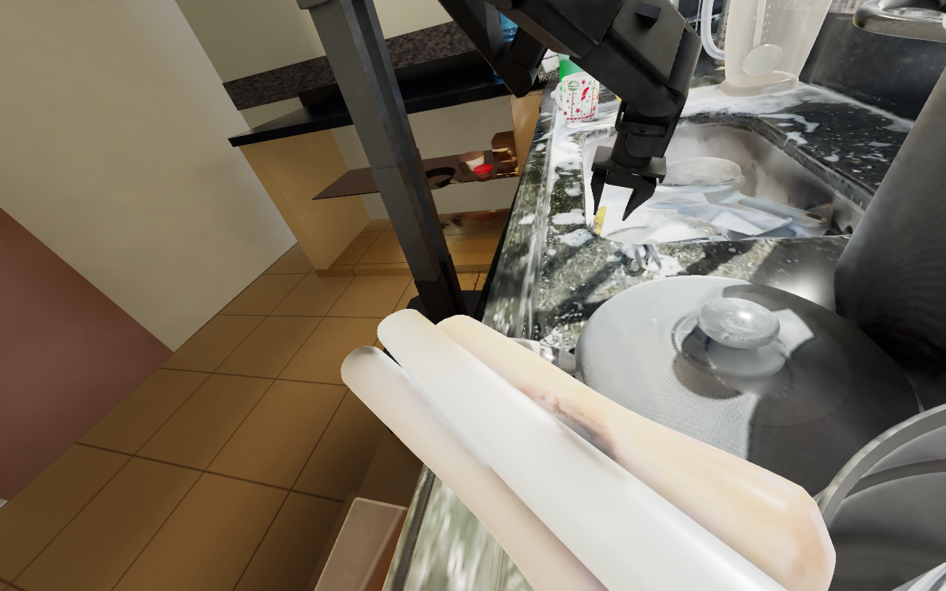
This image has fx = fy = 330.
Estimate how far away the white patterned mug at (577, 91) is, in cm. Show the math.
True size ~ 11.6 cm
Endpoints: (577, 73), (577, 122)
Apparent size = 122 - 73 = 49 px
Depth = focal length * true size / apparent size = 330 * 11.6 / 49 = 78.1 cm
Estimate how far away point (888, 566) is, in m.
0.149
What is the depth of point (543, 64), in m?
1.123
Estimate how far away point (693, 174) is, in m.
0.588
